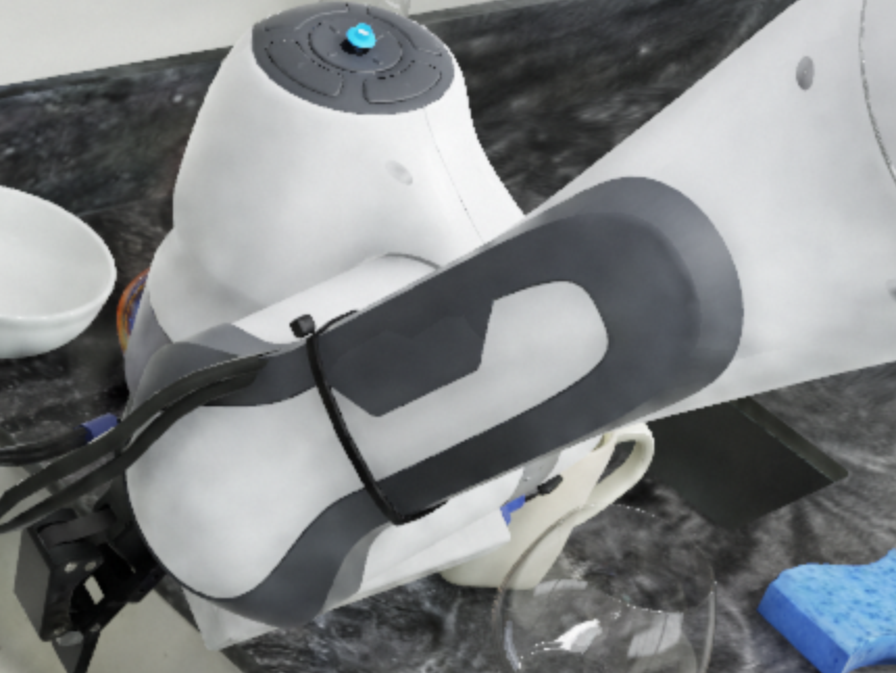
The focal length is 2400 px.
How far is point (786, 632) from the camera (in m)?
1.405
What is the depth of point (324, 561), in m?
0.741
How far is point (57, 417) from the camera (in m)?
1.356
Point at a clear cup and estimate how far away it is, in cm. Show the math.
Location: (584, 632)
Edge pixels: (508, 570), (708, 670)
Size in the image = sqrt((708 - 508)**2 + (670 - 570)**2) = 224 px
Actual size ~ 11.7 cm
Depth = focal length * actual size / size in the image = 2400 * 11.7 / 224 = 125.4 cm
